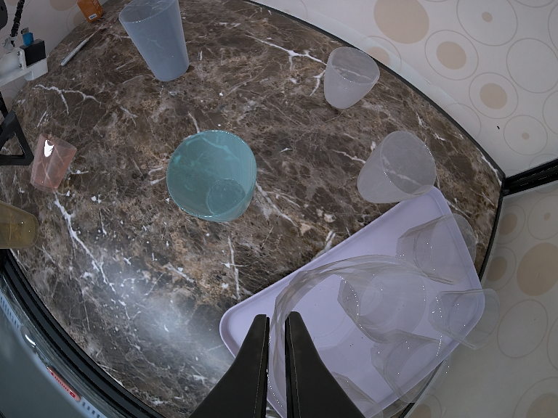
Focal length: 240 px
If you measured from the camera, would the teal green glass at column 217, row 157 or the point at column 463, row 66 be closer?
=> The teal green glass at column 217, row 157
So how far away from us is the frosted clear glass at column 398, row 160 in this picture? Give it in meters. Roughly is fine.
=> 0.29 m
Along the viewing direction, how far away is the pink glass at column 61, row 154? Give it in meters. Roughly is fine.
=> 0.25 m
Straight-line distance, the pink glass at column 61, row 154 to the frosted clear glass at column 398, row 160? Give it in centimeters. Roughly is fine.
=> 48 cm
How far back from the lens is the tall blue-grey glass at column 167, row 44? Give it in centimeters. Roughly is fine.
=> 26 cm
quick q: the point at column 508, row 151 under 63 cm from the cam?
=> Yes
